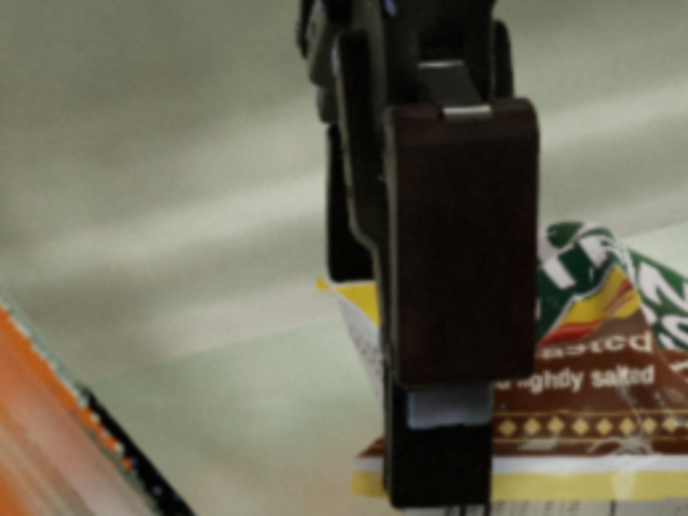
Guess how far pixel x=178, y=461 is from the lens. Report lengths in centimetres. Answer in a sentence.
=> From the viewpoint of this photo, pixel x=178, y=461 is 103.0 centimetres away.
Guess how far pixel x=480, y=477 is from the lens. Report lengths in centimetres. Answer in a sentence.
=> From the viewpoint of this photo, pixel x=480, y=477 is 93.5 centimetres away.
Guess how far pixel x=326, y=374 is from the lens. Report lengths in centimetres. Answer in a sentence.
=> From the viewpoint of this photo, pixel x=326, y=374 is 106.2 centimetres away.
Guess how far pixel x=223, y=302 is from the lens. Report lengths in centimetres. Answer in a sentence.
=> From the viewpoint of this photo, pixel x=223, y=302 is 108.3 centimetres away.
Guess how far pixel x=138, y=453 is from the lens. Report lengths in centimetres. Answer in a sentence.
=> From the viewpoint of this photo, pixel x=138, y=453 is 83.0 centimetres away.
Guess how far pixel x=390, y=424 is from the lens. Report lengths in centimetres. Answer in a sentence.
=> From the viewpoint of this photo, pixel x=390, y=424 is 92.6 centimetres away.
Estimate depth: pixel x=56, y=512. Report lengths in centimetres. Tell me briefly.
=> Judging by eye, pixel x=56, y=512 is 81.2 centimetres from the camera.
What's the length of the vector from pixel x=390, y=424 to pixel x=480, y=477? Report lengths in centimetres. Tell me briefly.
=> Going straight from pixel x=390, y=424 to pixel x=480, y=477 covers 2.3 centimetres.
